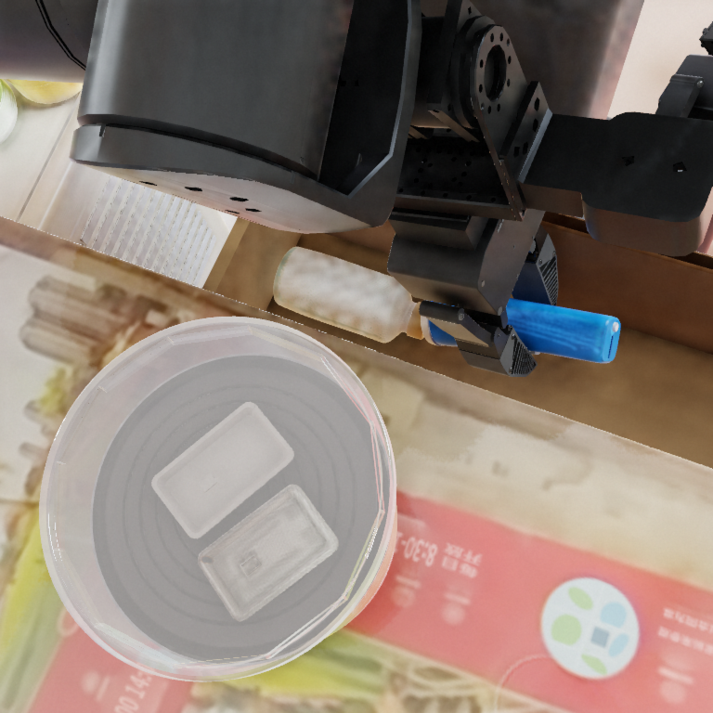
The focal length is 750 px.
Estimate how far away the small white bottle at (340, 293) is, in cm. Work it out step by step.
Physical size ≈ 10.8 cm
Edges: (276, 271), (410, 317)
Size in pixels = sqrt((410 - 276)^2 + (317 - 271)^2) = 142 px
Distance from the camera = focal length * physical size / size in pixels = 750 * 10.8 / 142 = 57.0 cm
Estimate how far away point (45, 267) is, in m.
0.474
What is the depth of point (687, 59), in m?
0.530
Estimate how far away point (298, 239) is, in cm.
63.5
